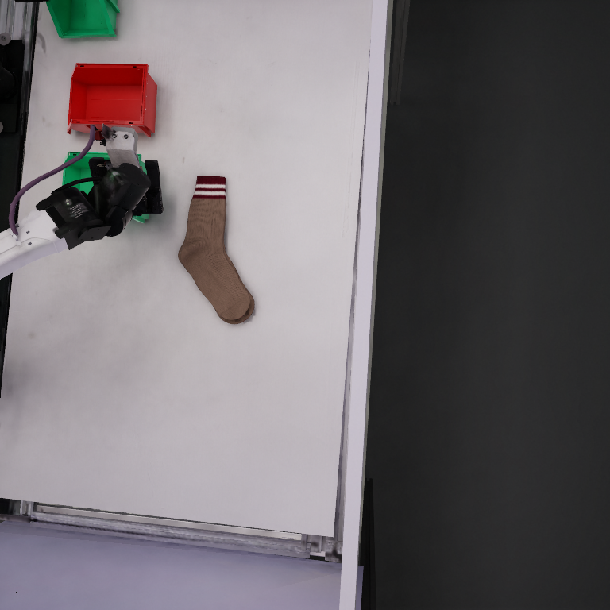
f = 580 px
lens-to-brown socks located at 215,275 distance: 1.12 metres
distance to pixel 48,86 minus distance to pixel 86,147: 0.30 metres
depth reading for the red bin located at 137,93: 1.18 metres
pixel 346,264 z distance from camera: 1.11 metres
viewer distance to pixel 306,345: 1.11 metres
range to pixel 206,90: 1.17 metres
